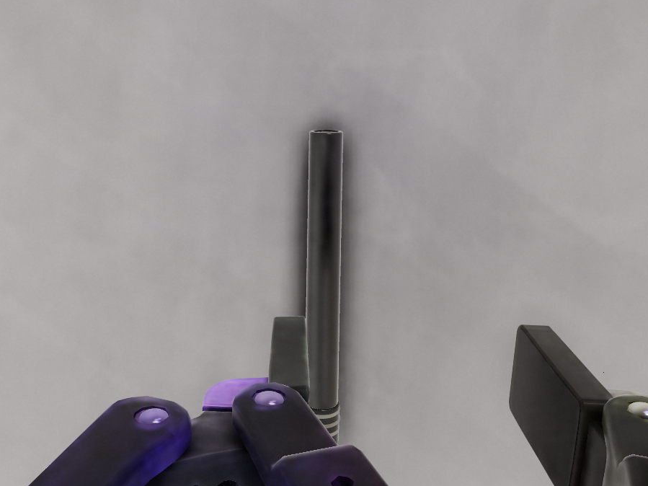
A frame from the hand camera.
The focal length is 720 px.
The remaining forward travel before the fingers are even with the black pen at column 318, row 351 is 0.041 meters.
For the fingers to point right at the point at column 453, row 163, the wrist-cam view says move up.
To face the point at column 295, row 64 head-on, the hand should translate 0.024 meters to the left and 0.063 meters up.
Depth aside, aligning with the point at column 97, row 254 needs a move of 0.083 meters to the left and 0.008 meters up.
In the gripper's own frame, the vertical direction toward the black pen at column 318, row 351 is down.
